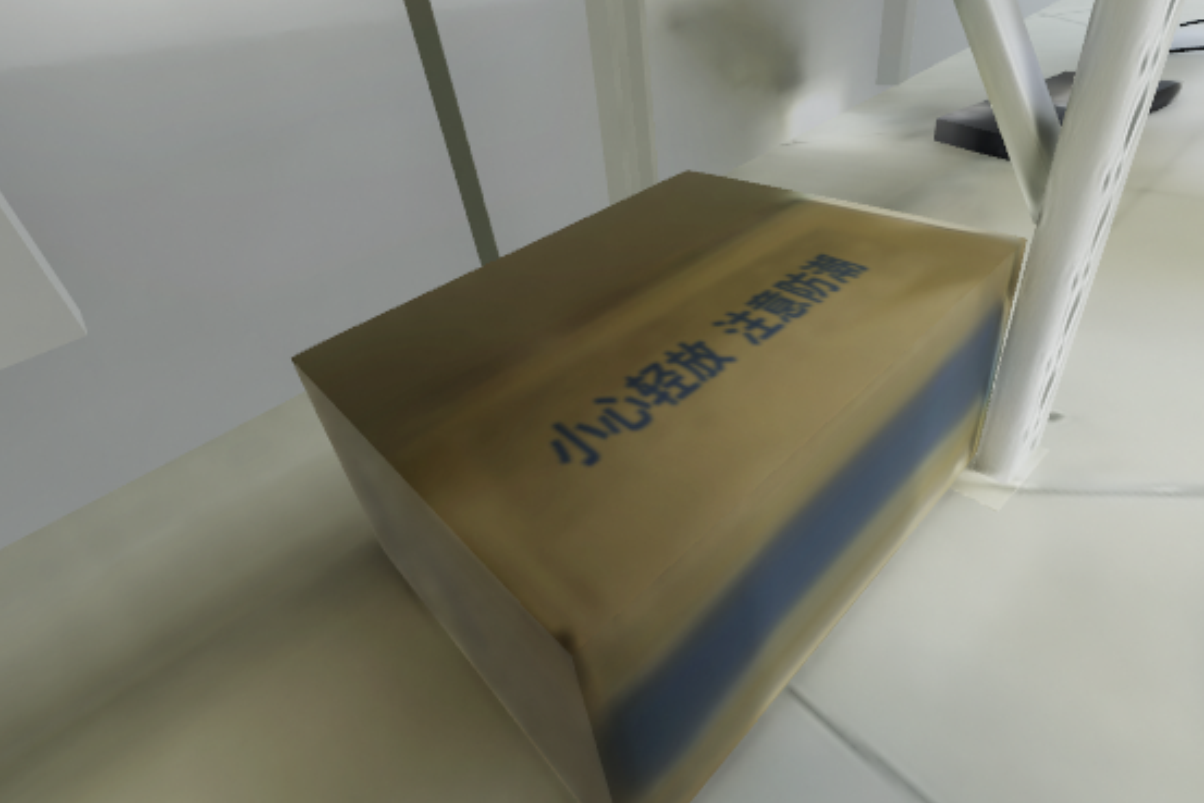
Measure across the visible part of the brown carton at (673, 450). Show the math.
True span ≈ 37.6 cm
Edges: (444, 627), (964, 226)
Span in the image = √((964 − 444)² + (627 − 226)²) = 657 px
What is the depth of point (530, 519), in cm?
24.9
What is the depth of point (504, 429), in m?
0.297
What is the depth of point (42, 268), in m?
0.417
